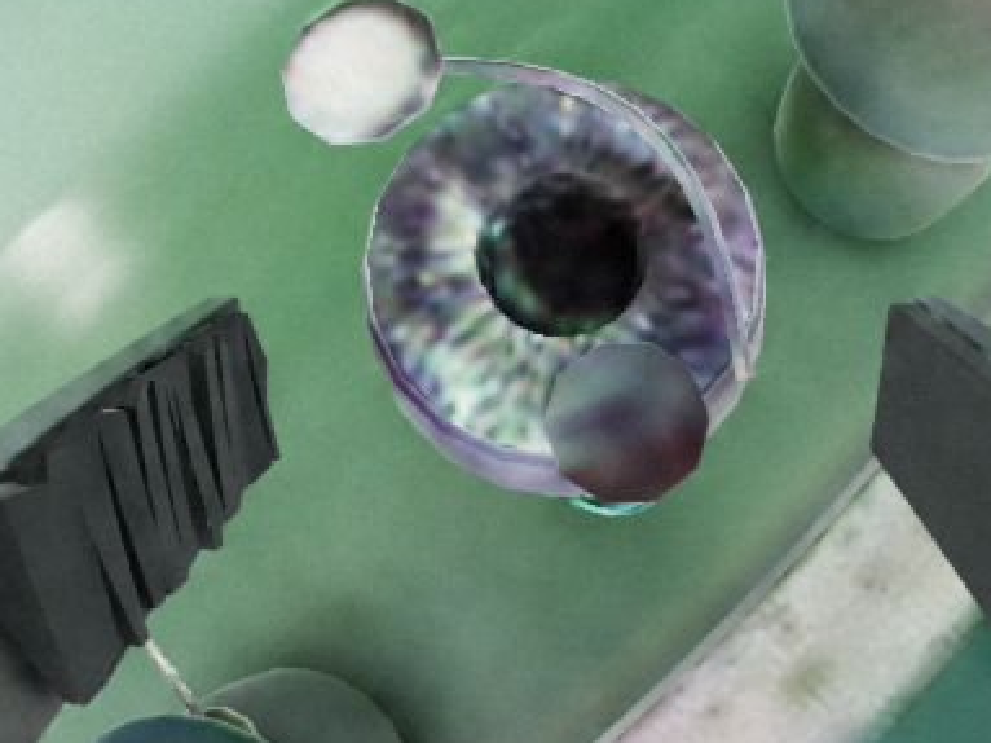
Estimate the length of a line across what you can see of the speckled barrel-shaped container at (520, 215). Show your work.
Actual size ≈ 4.3 cm
Opposite edges: (432, 445), (574, 78)
Apparent size = √((574 − 432)² + (445 − 78)²) = 394 px
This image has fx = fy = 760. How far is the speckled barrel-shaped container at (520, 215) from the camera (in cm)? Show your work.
Distance = focal length × actual size ÷ apparent size = 760 × 4.3 ÷ 394 = 8.3 cm
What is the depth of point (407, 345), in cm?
7.7
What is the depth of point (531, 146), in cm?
8.3
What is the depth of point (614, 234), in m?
0.090
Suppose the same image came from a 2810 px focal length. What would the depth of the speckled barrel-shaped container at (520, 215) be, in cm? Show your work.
Distance = focal length × actual size ÷ apparent size = 2810 × 4.3 ÷ 394 = 30.7 cm
